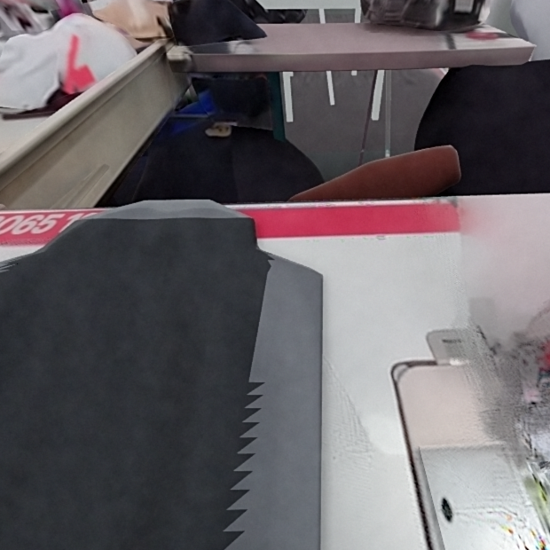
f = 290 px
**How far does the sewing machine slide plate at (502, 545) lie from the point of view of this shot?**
Maybe 98 mm.

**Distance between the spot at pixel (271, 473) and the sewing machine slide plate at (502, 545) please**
Close to 125 mm.

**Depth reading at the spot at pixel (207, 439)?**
Estimated at 161 mm.

